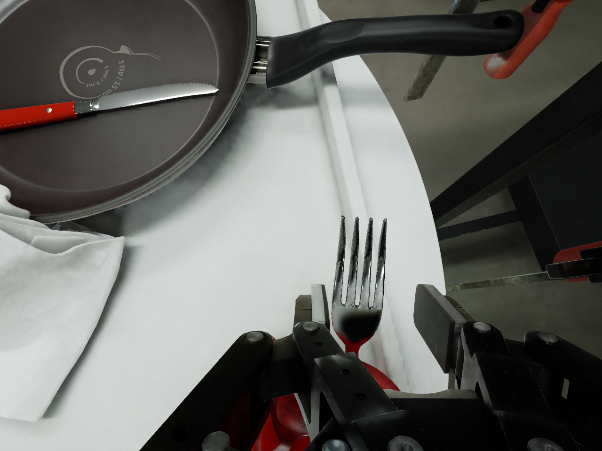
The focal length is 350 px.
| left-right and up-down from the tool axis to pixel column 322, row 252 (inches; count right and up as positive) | [-0.6, -0.6] |
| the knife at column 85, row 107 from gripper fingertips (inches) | 11.6 |
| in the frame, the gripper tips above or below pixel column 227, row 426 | above |
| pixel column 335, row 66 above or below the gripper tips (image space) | above |
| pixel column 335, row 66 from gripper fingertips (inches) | 10.0 |
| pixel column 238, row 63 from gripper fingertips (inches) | 9.7 |
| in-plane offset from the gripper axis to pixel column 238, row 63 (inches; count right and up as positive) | [-3.5, 5.6] |
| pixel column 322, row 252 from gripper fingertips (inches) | 4.8 |
